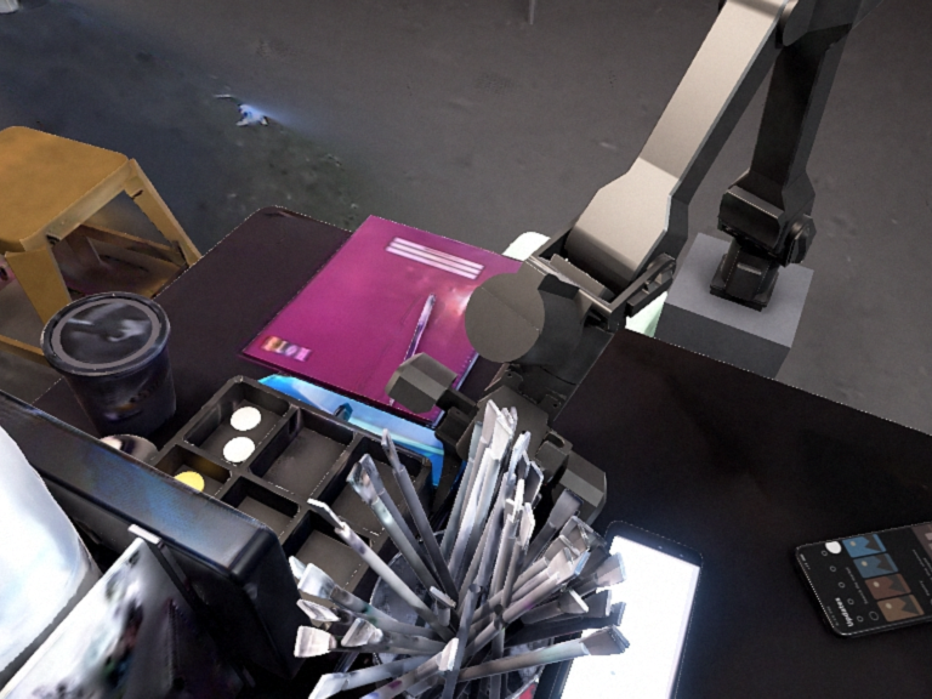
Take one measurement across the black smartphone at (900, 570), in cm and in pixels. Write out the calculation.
True size: about 8.0 cm
Opposite edges: (892, 529), (912, 624)
Apparent size = sqrt((912 - 892)^2 + (624 - 529)^2) = 97 px
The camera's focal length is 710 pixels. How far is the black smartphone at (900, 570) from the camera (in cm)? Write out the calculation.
Distance from the camera = focal length * true size / apparent size = 710 * 8.0 / 97 = 58.6 cm
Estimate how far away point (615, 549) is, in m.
0.560
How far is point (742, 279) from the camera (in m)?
0.755
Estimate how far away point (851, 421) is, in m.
0.681
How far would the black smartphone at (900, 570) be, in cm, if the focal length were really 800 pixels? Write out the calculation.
Distance from the camera = focal length * true size / apparent size = 800 * 8.0 / 97 = 66.0 cm
